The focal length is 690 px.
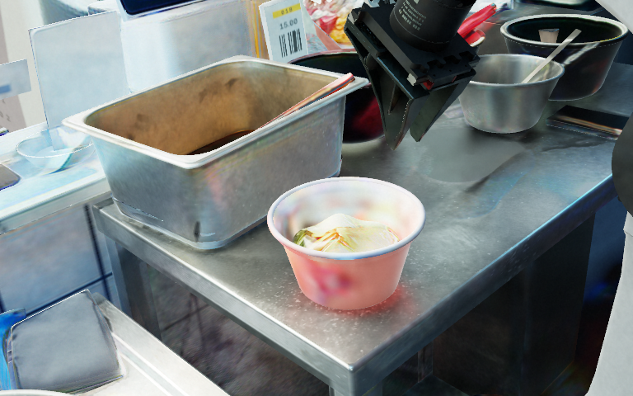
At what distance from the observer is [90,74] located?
1045 millimetres

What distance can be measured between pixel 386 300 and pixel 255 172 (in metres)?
0.23

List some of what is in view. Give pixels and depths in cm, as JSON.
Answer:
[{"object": "small clear dish", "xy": [36, 151], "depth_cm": 107.2}, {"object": "food", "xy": [342, 222], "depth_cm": 75.7}, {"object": "rectangular steel tub", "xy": [153, 162], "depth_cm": 80.9}, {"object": "dark rectangular slab", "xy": [574, 123], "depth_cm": 108.9}, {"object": "grey folded cloth", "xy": [80, 339], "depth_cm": 86.0}]

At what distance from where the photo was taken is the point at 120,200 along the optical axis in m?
0.92

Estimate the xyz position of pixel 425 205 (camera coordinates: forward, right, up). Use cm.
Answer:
(91.8, 14.5, -0.9)

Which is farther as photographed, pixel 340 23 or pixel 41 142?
pixel 340 23

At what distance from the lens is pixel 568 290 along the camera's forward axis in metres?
1.73

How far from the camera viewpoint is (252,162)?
0.83m

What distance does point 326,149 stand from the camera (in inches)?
37.24

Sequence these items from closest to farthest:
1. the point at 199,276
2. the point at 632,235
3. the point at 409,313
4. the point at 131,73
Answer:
the point at 632,235
the point at 409,313
the point at 199,276
the point at 131,73

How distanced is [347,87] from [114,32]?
14.64 inches

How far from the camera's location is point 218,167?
0.79m

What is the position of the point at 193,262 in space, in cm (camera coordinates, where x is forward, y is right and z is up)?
(83.2, -14.8, -7.8)

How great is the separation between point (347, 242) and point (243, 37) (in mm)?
652

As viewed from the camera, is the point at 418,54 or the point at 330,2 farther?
the point at 330,2

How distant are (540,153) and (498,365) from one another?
2.735ft

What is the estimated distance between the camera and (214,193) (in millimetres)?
800

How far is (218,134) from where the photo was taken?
108.4cm
